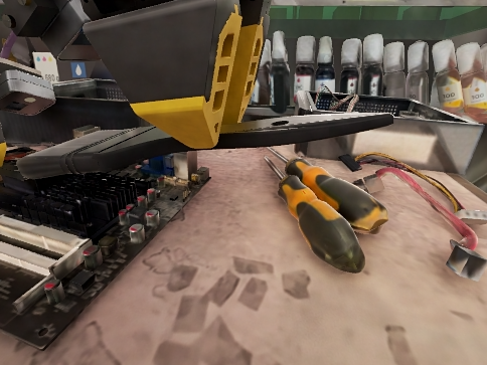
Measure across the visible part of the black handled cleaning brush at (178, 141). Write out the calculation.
True size: about 21.1 cm
Opposite edges: (16, 162), (393, 115)
Size in the image = sqrt((393 - 16)^2 + (162 - 115)^2) = 380 px
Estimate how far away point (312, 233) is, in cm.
16.5
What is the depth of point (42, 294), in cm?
12.9
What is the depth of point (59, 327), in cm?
11.4
